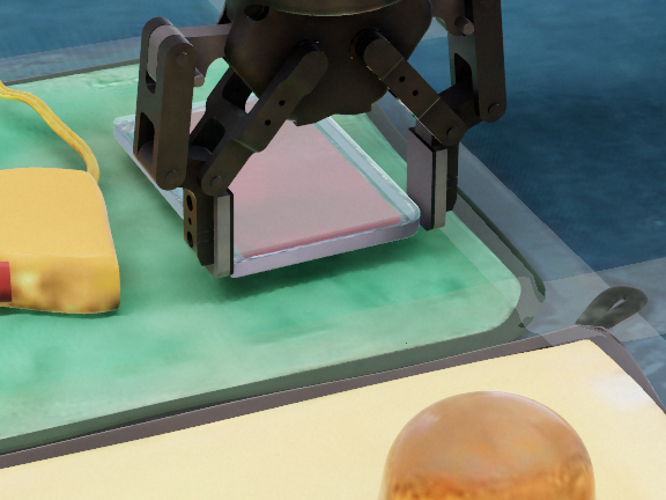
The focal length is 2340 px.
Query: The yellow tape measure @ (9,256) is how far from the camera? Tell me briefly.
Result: 88.8cm from the camera.
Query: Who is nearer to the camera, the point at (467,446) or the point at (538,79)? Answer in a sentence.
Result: The point at (467,446) is the nearer one.
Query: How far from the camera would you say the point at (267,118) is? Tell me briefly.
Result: Somewhere near 86.3cm.
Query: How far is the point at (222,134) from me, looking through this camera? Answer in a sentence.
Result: The camera is 88.7cm from the point at (222,134).
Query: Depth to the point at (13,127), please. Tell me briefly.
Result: Looks like 103.5cm.
